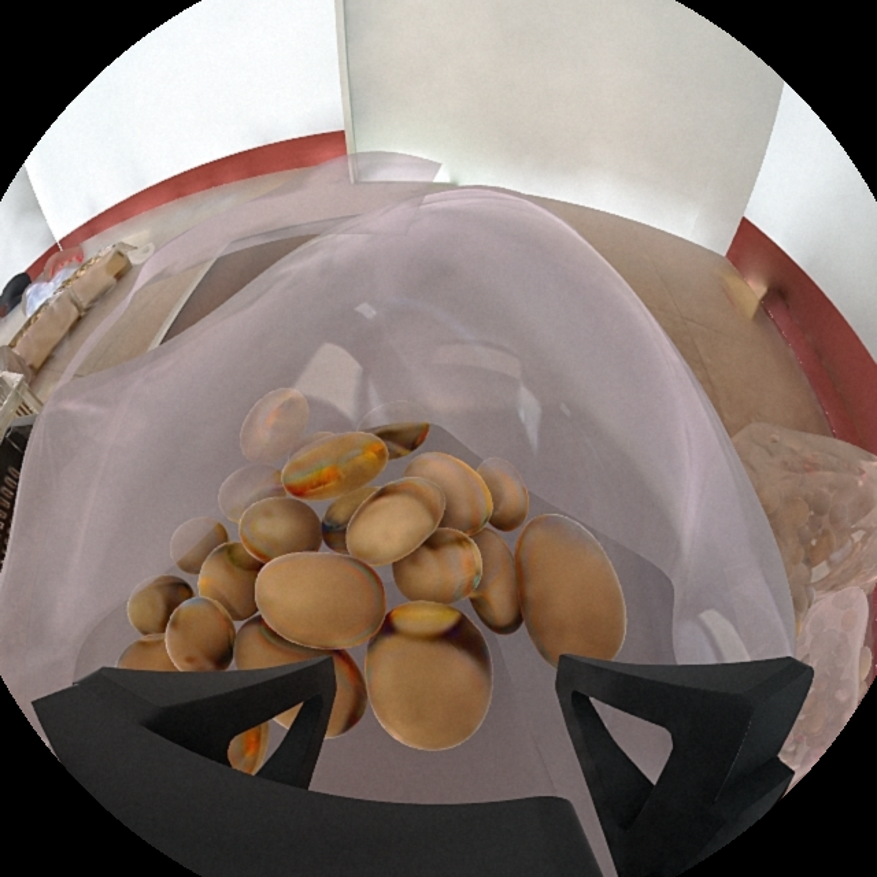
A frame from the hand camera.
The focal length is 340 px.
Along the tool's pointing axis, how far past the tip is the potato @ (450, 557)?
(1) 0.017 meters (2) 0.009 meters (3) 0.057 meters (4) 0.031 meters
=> 3
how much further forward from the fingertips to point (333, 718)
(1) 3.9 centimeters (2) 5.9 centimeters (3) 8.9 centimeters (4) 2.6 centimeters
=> 4
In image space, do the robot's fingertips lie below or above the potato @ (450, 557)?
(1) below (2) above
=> 1
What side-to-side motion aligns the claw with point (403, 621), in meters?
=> left 0.018 meters
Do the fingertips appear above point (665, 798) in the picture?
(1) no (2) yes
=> 2
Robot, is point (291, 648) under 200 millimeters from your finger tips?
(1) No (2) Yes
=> 2
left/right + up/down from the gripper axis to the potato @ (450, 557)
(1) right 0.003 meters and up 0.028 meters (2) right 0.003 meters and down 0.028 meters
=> 1
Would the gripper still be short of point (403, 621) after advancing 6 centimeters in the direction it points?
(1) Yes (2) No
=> 2
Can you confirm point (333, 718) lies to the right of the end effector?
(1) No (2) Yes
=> 1
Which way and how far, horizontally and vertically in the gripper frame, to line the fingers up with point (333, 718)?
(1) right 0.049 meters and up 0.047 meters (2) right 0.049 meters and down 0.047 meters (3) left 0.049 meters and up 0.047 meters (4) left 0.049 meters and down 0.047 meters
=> 4
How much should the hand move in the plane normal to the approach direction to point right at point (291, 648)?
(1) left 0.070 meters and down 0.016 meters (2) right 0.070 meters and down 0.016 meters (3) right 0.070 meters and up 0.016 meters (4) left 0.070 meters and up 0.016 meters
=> 1
